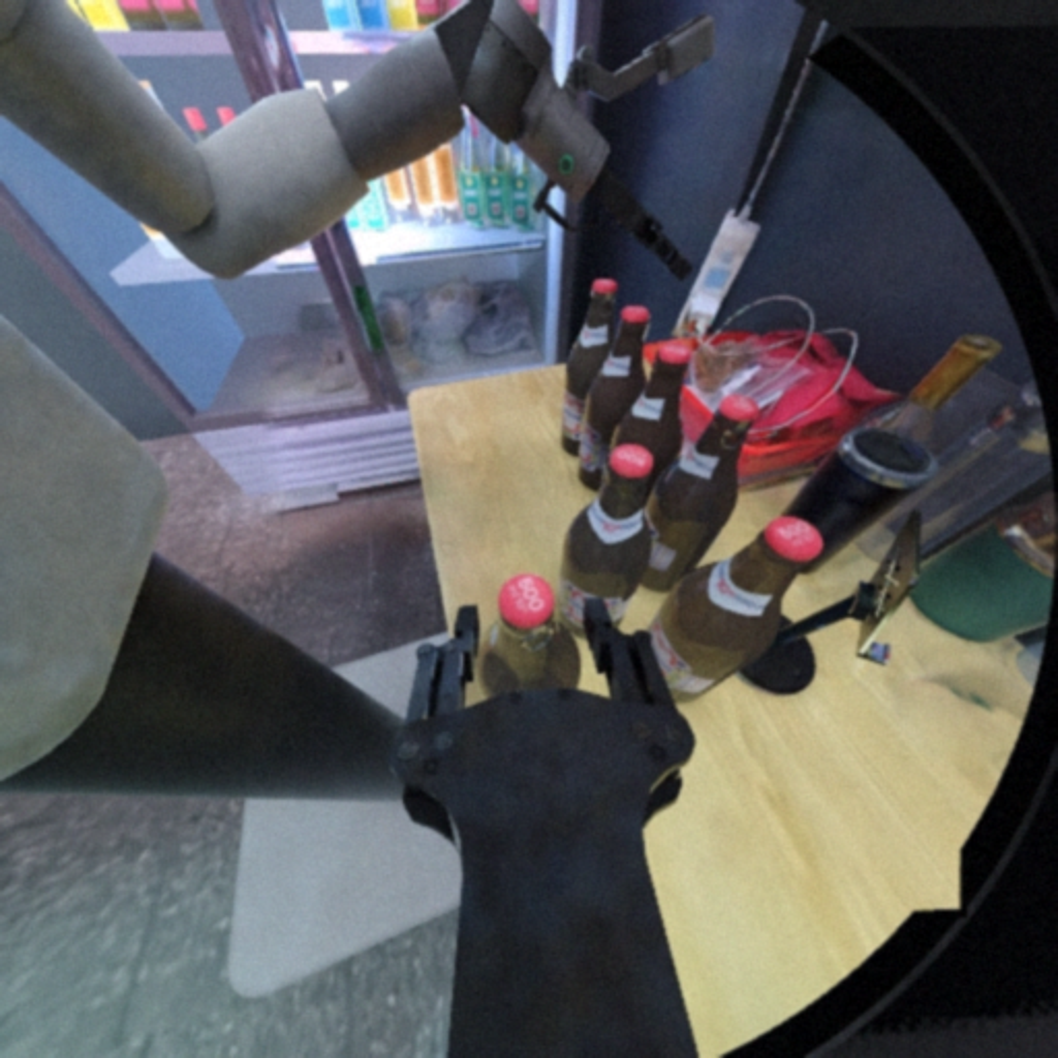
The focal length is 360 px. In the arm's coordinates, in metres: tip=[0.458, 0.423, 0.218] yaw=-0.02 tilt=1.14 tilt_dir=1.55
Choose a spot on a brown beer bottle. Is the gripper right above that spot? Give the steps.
Brown beer bottle: pixel (716, 633)
Spot straight below the gripper: (531, 710)
Error right in the picture ≈ 0.126 m
Error up in the picture ≈ 0.011 m
Picture right, in the arm's axes = (cos(yaw), sin(yaw)) = (cos(-0.02), sin(-0.02)) = (1.000, -0.020)
Picture up, in the arm's axes = (-sin(yaw), cos(yaw)) = (0.020, 1.000)
Move = error right × picture right + error up × picture up = 0.126 × (1.000, -0.020) + 0.011 × (0.020, 1.000) = (0.126, 0.008) m
Target = tip + move = (0.458, 0.423) + (0.126, 0.008) = (0.584, 0.431) m
Length of the move = √(0.126² + 0.008²) = 0.126 m
Lined up (within 0.02 m)? 0.126 ≥ 0.02, so no
